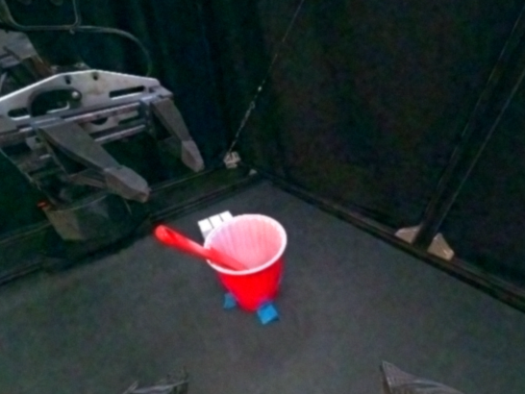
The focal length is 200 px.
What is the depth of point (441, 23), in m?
0.220
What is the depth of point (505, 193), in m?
0.234
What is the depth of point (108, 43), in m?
0.450
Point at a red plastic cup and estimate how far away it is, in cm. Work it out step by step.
Position in the image: (257, 236)
Edge pixels: (226, 220), (277, 287)
Apparent size = √((277 − 226)² + (287 − 220)²) = 84 px
Physical size ≈ 11.4 cm
Distance from the camera = focal length × physical size / apparent size = 200 × 11.4 / 84 = 27.1 cm
